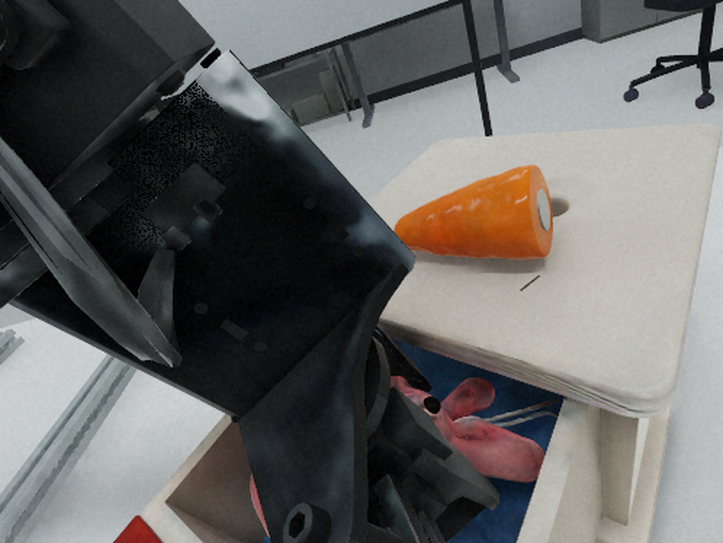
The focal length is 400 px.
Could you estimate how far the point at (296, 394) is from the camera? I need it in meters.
0.074
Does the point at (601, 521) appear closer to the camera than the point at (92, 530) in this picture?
yes
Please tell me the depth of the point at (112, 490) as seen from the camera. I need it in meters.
0.276
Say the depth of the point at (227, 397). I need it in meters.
0.078
